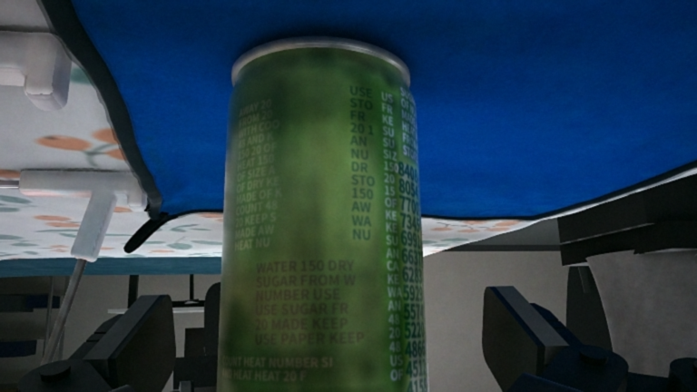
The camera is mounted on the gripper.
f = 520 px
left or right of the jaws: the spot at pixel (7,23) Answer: left
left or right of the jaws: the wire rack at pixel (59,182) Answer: left
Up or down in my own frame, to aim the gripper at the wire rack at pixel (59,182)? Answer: up
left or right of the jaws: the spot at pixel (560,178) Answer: right
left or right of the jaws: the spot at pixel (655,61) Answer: right
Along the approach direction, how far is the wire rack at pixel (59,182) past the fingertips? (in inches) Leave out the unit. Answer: 5.2
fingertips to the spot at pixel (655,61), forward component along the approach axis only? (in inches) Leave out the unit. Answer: 0.9
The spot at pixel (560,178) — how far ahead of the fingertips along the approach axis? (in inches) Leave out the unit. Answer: 5.8
